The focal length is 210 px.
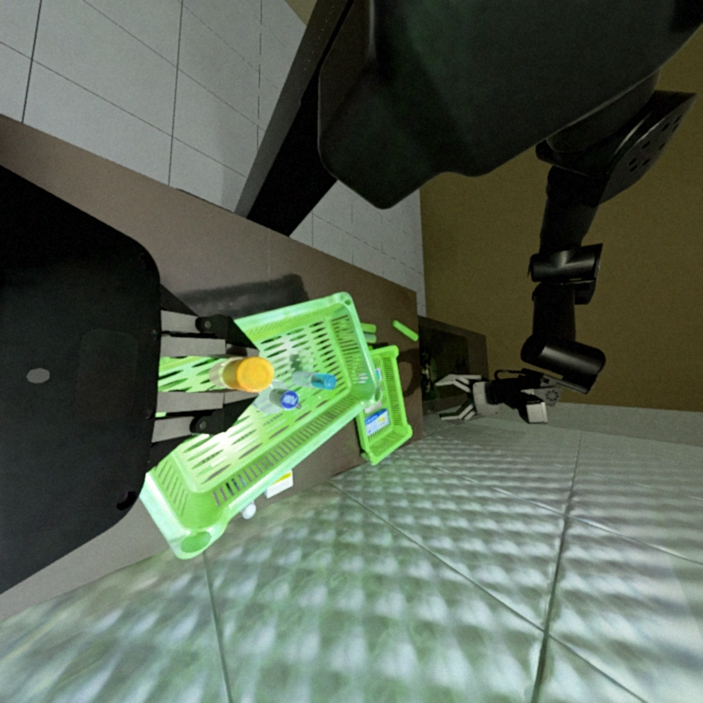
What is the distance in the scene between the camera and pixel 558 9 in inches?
6.49

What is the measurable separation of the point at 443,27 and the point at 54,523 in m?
0.362

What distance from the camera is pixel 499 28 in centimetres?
17.4

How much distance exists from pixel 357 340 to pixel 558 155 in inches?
16.92

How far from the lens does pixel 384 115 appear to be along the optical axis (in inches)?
9.90

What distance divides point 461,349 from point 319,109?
4.435 feet

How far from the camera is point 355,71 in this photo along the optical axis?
0.244 m

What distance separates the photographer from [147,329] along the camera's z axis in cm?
6.3

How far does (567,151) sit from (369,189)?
0.954 ft

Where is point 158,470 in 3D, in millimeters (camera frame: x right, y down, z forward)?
(-175, 108, 188)

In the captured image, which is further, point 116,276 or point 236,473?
point 236,473

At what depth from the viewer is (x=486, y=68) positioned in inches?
7.76

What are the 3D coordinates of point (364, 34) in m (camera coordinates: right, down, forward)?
(0.015, -0.358, 0.233)

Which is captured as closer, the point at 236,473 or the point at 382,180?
the point at 236,473

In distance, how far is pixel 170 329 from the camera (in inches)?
3.53

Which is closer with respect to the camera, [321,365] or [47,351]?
[47,351]

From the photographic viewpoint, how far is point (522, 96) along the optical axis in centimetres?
21.8
